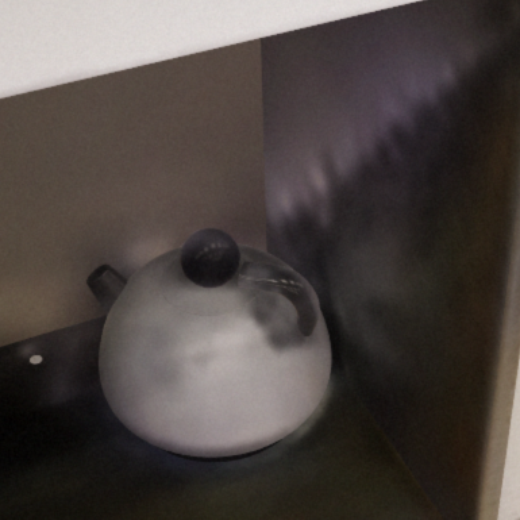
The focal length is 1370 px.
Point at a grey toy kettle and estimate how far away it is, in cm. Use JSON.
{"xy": [257, 399], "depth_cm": 72.9}
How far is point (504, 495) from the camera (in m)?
0.713
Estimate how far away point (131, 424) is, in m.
0.746
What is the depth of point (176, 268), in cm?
75.3
